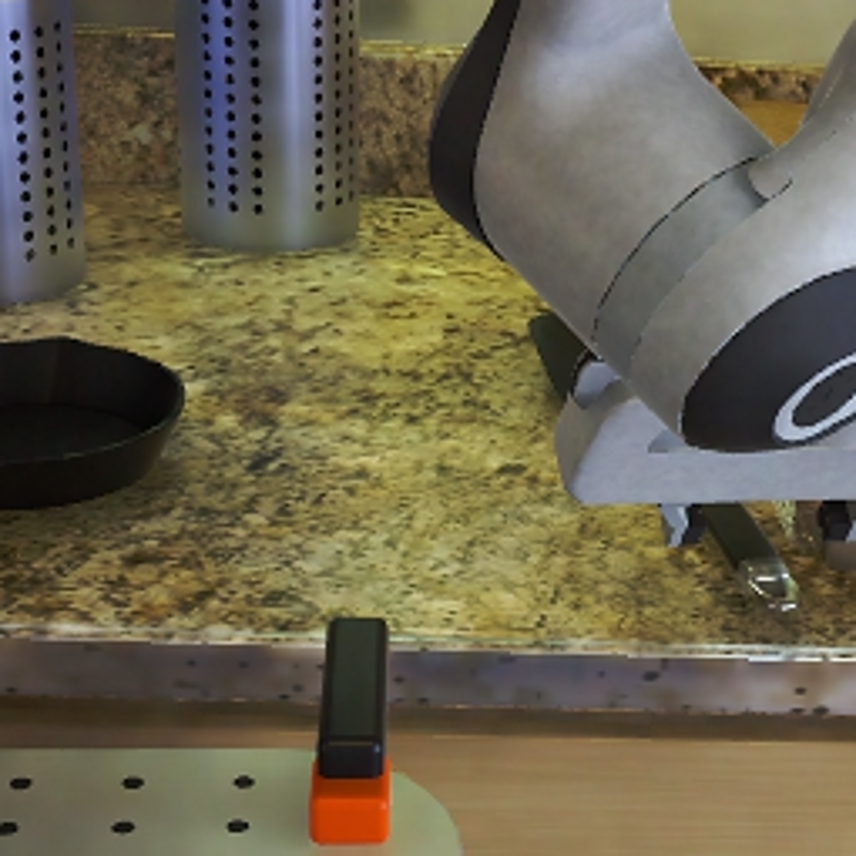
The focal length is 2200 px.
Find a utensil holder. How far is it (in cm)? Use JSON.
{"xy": [300, 18], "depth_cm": 134.5}
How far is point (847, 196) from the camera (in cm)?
72.6
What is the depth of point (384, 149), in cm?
151.3
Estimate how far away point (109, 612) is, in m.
0.962
